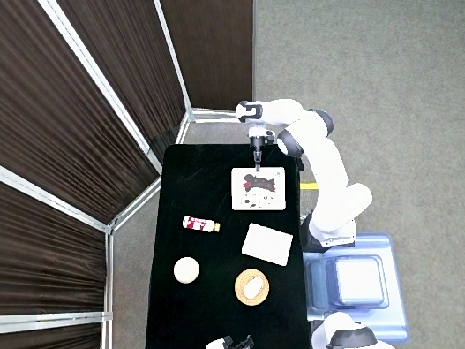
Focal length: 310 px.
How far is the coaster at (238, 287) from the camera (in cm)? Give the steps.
Real size ≈ 15.6 cm
Opposite edges: (251, 269), (251, 305)
Apparent size = 305 - 269 = 36 px
Distance from the camera = focal length * real size / apparent size = 310 * 15.6 / 36 = 134.3 cm
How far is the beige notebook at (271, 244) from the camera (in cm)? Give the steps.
Real size ≈ 21.4 cm
Opposite edges: (246, 237), (289, 250)
Apparent size = sqrt((289 - 246)^2 + (250 - 237)^2) = 45 px
Distance from the camera = focal length * real size / apparent size = 310 * 21.4 / 45 = 147.4 cm
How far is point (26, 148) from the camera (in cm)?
128.0
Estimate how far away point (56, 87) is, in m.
1.209
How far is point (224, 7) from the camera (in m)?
1.610
